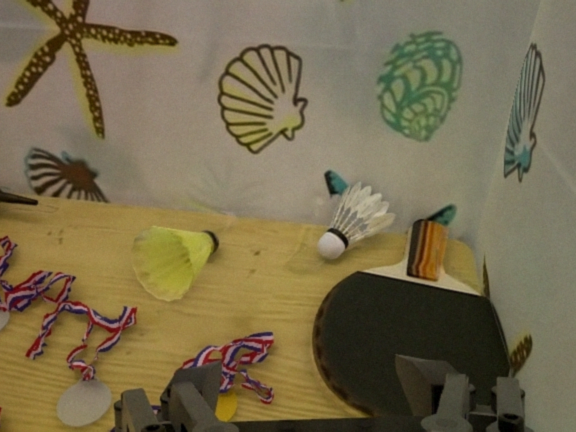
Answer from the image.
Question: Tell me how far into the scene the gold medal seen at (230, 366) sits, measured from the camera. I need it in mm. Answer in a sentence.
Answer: The depth of the gold medal seen at (230, 366) is 415 mm.

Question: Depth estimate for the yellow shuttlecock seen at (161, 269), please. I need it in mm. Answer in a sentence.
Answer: The distance between the camera and the yellow shuttlecock seen at (161, 269) comes out to 497 mm.

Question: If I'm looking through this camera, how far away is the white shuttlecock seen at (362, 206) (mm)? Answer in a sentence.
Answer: The range from the camera to the white shuttlecock seen at (362, 206) is 527 mm.

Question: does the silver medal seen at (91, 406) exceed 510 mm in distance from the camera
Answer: no

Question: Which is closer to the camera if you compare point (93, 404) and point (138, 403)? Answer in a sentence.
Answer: Weighing point (93, 404) against point (138, 403) for camera distance, the nearer is point (138, 403).

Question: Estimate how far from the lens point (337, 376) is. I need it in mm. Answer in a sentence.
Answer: From where the picture was taken, point (337, 376) is about 398 mm away.

